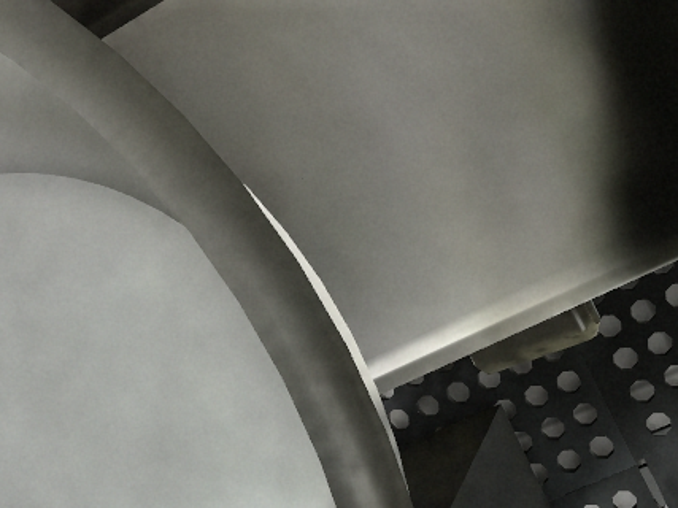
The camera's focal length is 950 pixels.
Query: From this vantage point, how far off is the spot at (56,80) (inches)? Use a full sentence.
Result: Relative to the camera, the spot at (56,80) sits at a depth of 3.1 inches.
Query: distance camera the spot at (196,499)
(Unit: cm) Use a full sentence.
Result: Seen from the camera, the spot at (196,499) lies at a depth of 14.0 centimeters.
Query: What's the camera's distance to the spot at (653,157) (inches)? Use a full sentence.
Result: Relative to the camera, the spot at (653,157) sits at a depth of 5.2 inches.
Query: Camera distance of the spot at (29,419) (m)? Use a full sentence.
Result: Looking through the camera, the spot at (29,419) is about 0.144 meters away.
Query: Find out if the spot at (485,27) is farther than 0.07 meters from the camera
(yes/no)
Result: yes
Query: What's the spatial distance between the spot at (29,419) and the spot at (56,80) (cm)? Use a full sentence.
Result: Going straight from the spot at (29,419) to the spot at (56,80) covers 7.9 centimeters.
